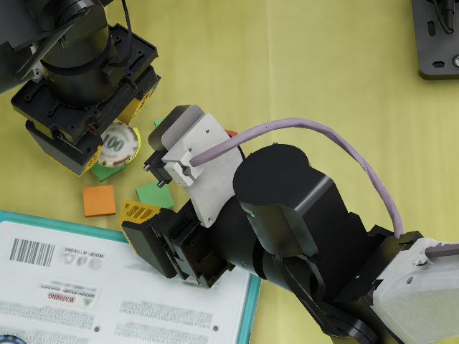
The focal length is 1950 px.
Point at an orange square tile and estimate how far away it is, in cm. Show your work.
Location: (105, 203)
Opposite edges: (83, 202), (113, 199)
Apparent size = √((113 − 83)² + (202 − 199)²) = 30 px
Actual size ≈ 2.5 cm
Distance from the camera = focal length × actual size ÷ apparent size = 1950 × 2.5 ÷ 30 = 162.5 cm
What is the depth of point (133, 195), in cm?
162.7
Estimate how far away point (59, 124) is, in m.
1.464
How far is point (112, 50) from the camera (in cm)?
143.8
